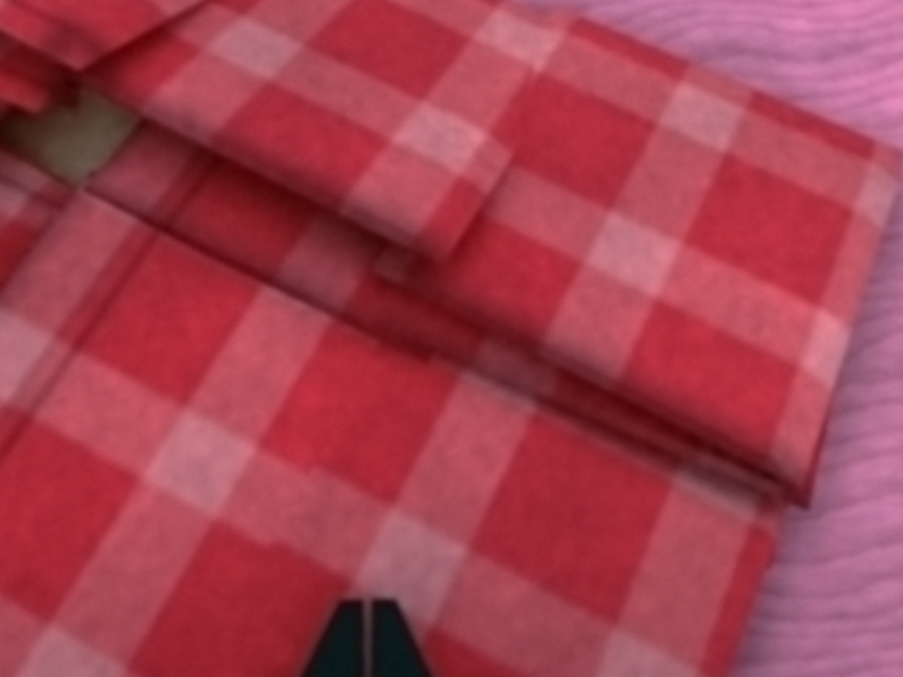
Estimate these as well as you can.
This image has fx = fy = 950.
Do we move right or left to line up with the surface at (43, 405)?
left
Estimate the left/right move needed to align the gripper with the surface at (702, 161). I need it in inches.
2.5 inches right
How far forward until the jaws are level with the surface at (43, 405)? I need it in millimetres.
42 millimetres
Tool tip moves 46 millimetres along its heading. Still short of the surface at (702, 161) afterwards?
yes
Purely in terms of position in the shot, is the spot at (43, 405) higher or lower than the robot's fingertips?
higher
